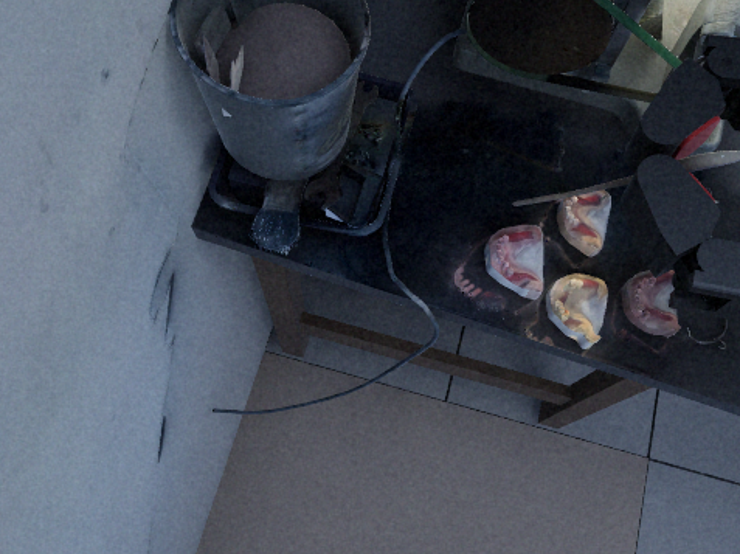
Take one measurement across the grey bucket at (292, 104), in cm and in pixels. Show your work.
Actual span ≈ 15.2 cm
Edges: (201, 92), (367, 9)
Span in the image = √((367 - 201)² + (92 - 9)²) = 186 px
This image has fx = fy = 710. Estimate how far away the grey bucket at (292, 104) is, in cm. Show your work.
Depth = focal length × actual span / span in the image = 710 × 15.2 / 186 = 58.0 cm
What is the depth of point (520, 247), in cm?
75.5
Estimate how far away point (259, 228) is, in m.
0.68
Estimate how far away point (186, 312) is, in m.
0.83
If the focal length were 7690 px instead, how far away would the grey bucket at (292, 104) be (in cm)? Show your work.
Depth = focal length × actual span / span in the image = 7690 × 15.2 / 186 = 628.4 cm
